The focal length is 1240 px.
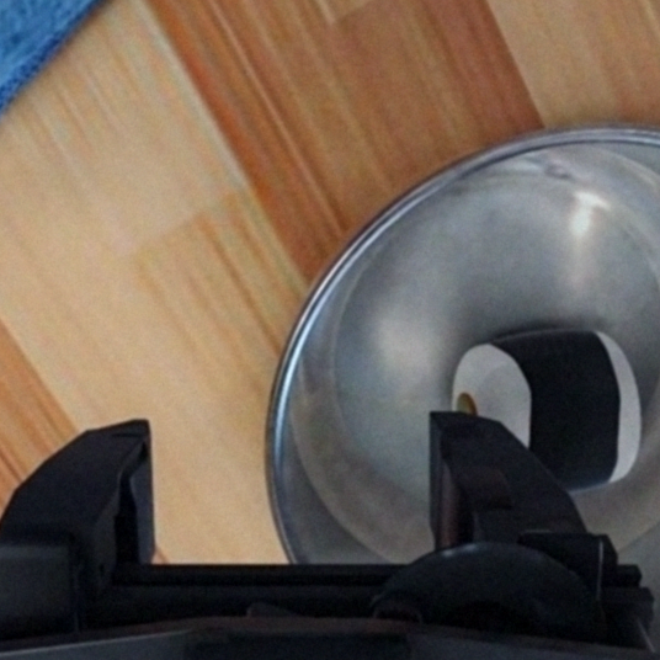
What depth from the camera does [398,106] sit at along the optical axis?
0.262m

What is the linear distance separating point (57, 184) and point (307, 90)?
55 mm

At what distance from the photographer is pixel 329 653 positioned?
150 mm

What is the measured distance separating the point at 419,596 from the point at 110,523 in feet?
0.151

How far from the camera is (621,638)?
168 mm

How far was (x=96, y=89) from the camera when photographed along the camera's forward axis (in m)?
0.251

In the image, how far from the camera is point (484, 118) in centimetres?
26.6

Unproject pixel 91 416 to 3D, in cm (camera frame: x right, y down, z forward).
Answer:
(-5.3, 1.9, 27.3)

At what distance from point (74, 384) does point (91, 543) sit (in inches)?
4.14

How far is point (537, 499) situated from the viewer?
0.606ft

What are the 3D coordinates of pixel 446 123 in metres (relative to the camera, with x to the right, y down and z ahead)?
(0.024, -0.043, 0.265)

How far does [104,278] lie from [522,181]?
0.302 ft

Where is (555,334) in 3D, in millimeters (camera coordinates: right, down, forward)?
(47, 1, 263)

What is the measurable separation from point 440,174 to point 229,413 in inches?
3.41

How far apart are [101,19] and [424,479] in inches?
4.91

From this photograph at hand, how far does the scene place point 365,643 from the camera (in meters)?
0.152

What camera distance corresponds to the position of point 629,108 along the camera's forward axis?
0.888 feet

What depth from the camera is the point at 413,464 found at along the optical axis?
28.8 cm
